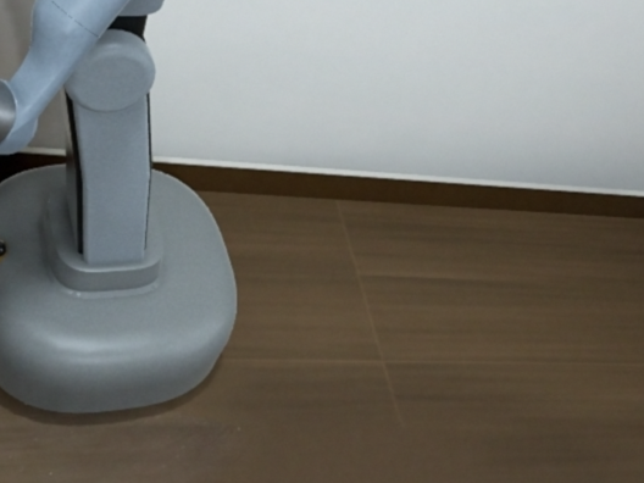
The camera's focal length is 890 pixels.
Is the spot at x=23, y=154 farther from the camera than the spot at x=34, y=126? Yes
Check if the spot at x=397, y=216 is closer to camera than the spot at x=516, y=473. No
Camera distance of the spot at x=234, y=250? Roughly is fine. About 2.3 m
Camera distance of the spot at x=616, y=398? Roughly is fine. About 2.4 m
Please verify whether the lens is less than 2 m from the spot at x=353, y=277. No
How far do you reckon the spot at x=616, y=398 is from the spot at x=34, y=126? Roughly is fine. About 1.8 m
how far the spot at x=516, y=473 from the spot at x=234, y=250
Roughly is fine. About 0.9 m
